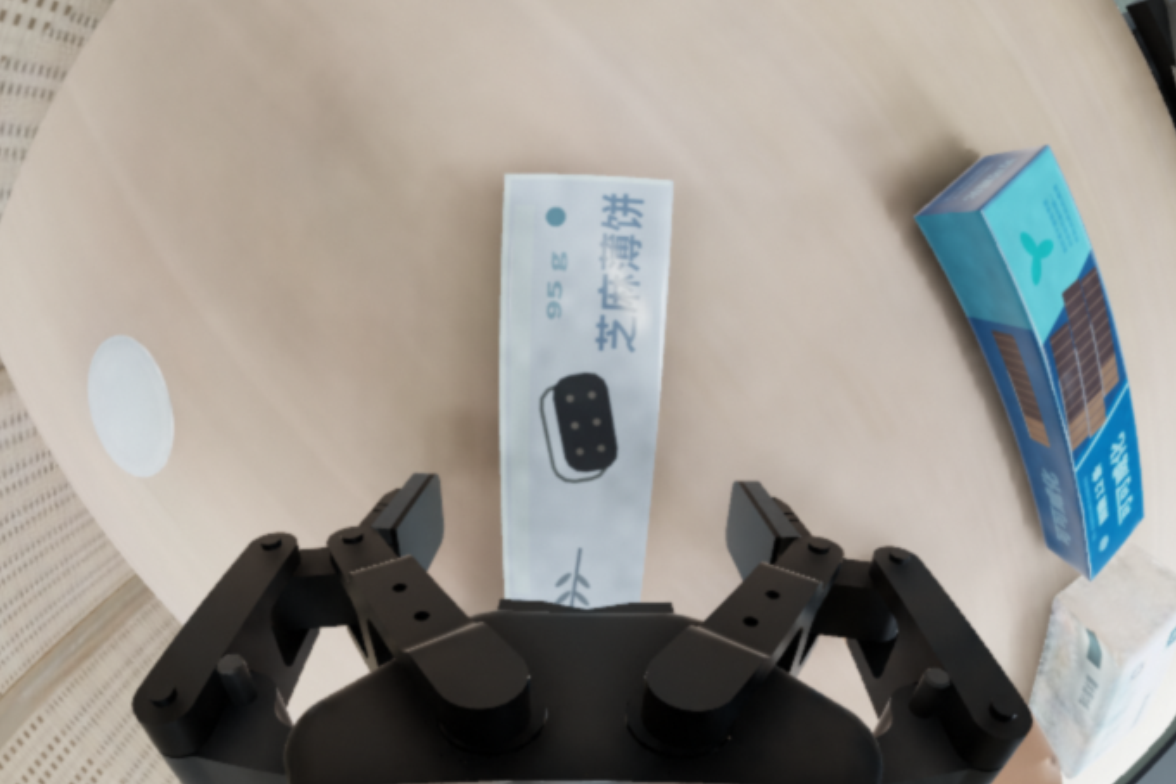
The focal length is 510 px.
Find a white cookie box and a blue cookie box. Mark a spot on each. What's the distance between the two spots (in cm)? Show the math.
White cookie box: pixel (558, 474), depth ≈ 14.5 cm
Blue cookie box: pixel (1045, 353), depth ≈ 13.8 cm
Offset in the image plane ≈ 18.4 cm
Depth offset = 14.5 − 13.8 = 0.7 cm
Distance = √(offset in the image plane² + depth offset²) = √(18.4² + 0.7²) = 18.4 cm
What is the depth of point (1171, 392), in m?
0.18
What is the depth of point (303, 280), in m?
0.17
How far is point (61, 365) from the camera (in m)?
0.18
